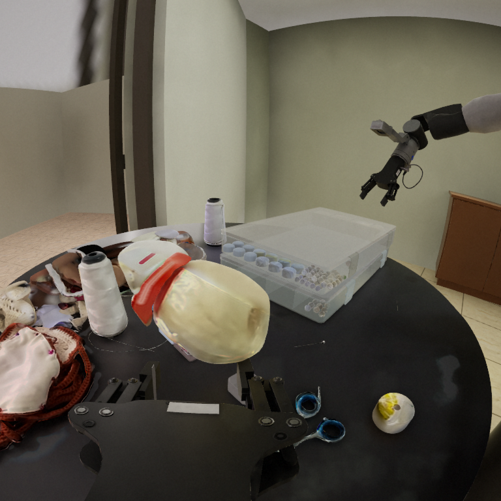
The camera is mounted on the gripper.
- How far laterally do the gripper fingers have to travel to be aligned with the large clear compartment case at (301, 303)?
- Right: 13.0 centimeters
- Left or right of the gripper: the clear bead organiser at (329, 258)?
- Right
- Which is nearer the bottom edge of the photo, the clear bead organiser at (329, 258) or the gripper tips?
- The gripper tips
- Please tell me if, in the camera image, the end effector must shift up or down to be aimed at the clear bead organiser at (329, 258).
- Up
